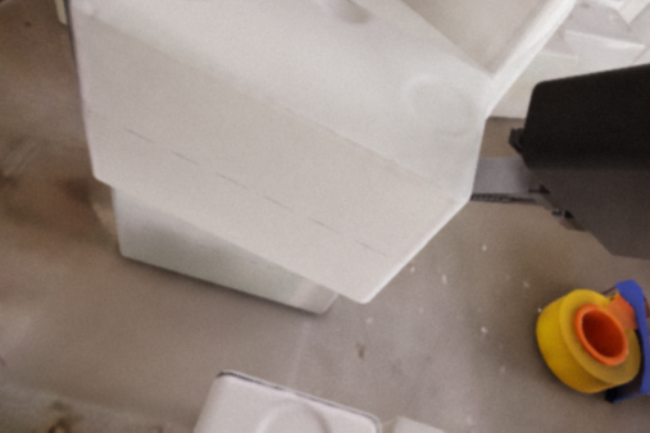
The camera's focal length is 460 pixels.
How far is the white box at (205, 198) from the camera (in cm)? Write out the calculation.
True span: about 21.4 cm
Endpoints: (87, 141), (384, 284)
Apparent span = sqrt((384 - 87)^2 + (284 - 141)^2) = 330 px
Distance from the camera = focal length * true span / apparent span = 460 * 21.4 / 330 = 29.8 cm
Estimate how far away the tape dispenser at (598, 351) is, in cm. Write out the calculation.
True span: about 13.8 cm
Endpoints: (587, 289), (608, 402)
Apparent span = sqrt((608 - 587)^2 + (402 - 289)^2) = 115 px
Distance from the camera = focal length * true span / apparent span = 460 * 13.8 / 115 = 55.2 cm
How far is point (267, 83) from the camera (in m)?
0.226
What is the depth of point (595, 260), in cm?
71.1
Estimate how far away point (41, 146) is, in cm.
50.0
